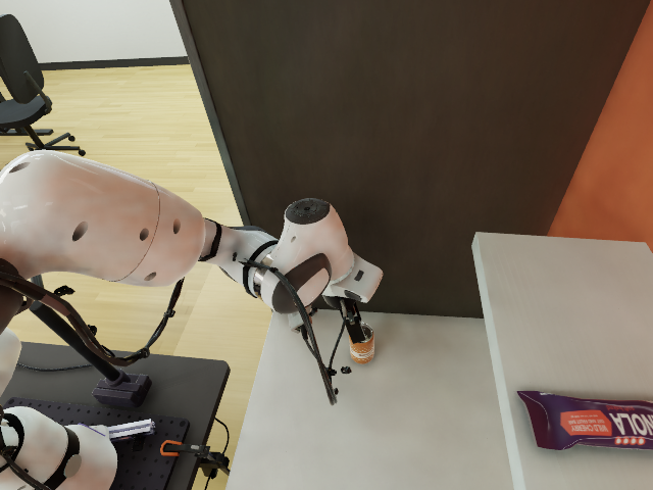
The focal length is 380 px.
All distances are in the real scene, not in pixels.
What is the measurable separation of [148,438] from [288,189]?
60.5 centimetres

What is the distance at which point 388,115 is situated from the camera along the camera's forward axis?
0.630m

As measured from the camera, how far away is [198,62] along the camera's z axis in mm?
604

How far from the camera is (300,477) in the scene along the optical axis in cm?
77.6

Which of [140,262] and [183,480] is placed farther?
[183,480]

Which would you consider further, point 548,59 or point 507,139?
point 507,139

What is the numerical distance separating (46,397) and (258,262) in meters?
0.744

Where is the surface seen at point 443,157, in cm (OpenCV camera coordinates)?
(20.4, -15.2, 67.2)

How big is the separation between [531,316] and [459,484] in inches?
20.21

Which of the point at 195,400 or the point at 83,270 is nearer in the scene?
the point at 83,270

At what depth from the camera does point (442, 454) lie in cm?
78.1

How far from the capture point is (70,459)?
0.644 m

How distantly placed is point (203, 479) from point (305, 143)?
59.32 inches

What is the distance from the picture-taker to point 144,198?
0.362 m

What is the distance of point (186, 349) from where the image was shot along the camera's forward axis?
1992 millimetres

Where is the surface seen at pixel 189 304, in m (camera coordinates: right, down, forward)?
(-0.782, 0.340, 2.194)

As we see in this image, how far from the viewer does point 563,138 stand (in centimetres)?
61.9
